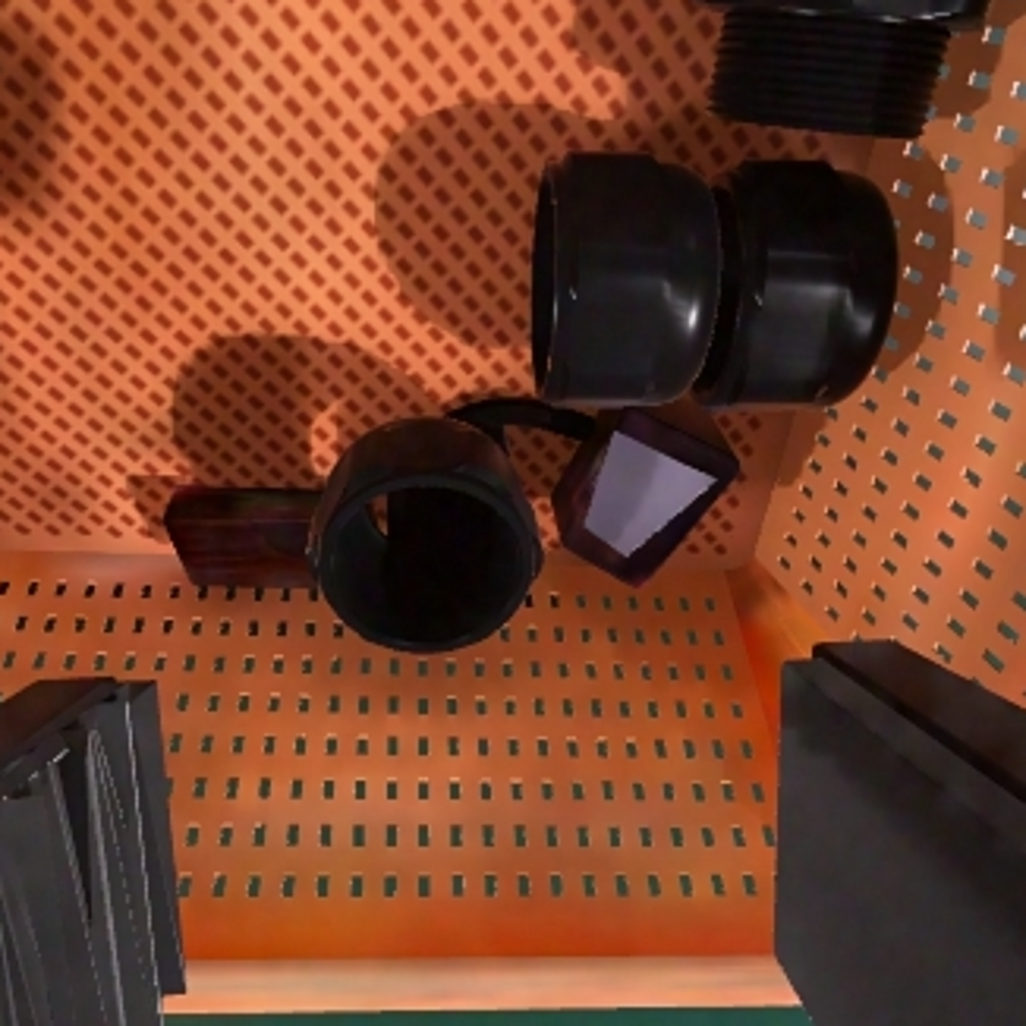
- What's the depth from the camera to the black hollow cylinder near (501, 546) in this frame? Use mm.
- Looks like 186 millimeters.
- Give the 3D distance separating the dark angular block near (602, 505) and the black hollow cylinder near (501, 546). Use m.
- Just about 0.021 meters.
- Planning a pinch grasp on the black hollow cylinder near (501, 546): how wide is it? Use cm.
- About 4.1 centimeters across.
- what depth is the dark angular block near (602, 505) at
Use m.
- Roughly 0.184 meters from the viewpoint.
